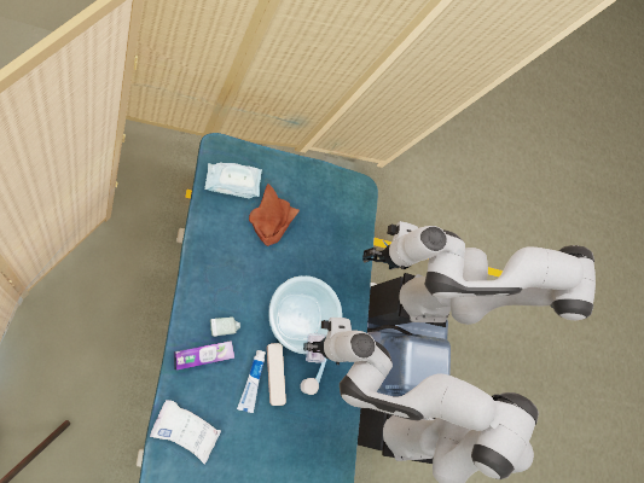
Which is more close to camera, the purple toothpaste carton at [192, 359] or the thin dark stand at [32, 455]?
the purple toothpaste carton
Which is more close to camera, the white soft package at [186, 436] or the reddish-brown cloth at [262, 220]?
the white soft package
Which is more close to camera, pixel [373, 196] or the small pale green packet at [216, 330]?
the small pale green packet at [216, 330]
Which is more close to camera, pixel [197, 105] or pixel [255, 192]?
pixel [255, 192]
